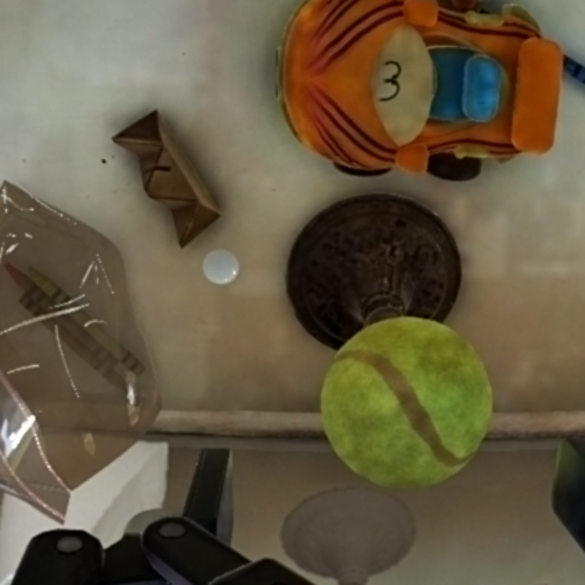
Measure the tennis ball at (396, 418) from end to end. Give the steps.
Actual size ≈ 6.1 cm
Edges: (365, 476), (447, 326)
Apparent size = sqrt((447 - 365)^2 + (476 - 326)^2) = 171 px
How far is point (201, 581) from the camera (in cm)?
9.4
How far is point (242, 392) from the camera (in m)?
0.372
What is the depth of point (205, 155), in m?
0.308
